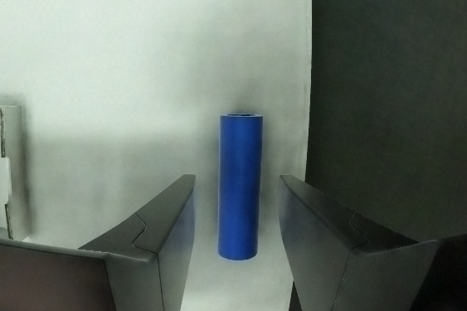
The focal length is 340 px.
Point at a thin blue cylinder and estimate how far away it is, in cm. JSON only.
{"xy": [237, 229], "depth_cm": 10.8}
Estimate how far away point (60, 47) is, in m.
0.120
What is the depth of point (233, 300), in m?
0.125
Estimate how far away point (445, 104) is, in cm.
12.7
